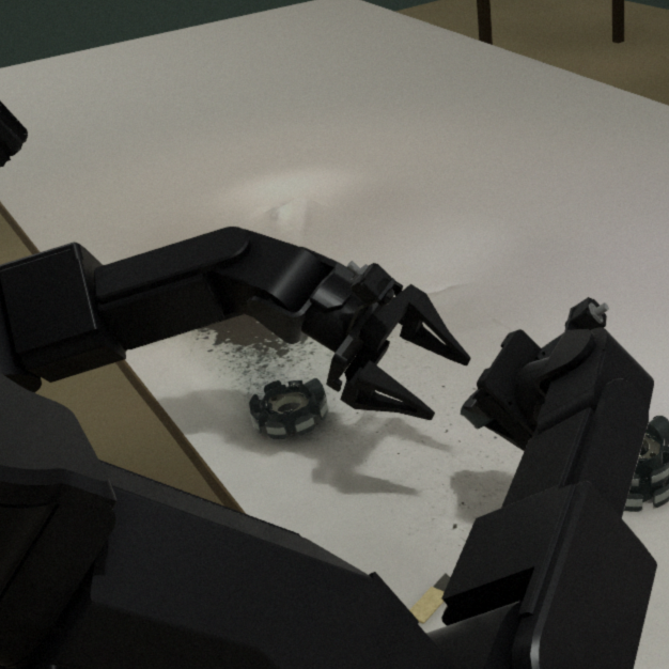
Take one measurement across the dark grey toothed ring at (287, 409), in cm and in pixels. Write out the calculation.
Actual span ≈ 8.9 cm
Edges: (249, 411), (327, 407)
Apparent span = sqrt((327 - 249)^2 + (411 - 407)^2) = 78 px
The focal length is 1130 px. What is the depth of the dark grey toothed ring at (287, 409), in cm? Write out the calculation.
Distance = focal length * actual span / apparent span = 1130 * 8.9 / 78 = 128.9 cm
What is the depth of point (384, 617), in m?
0.55
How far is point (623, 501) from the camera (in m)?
0.76
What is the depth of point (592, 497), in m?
0.69
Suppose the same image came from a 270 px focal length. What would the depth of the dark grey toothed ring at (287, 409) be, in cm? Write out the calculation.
Distance = focal length * actual span / apparent span = 270 * 8.9 / 78 = 30.8 cm
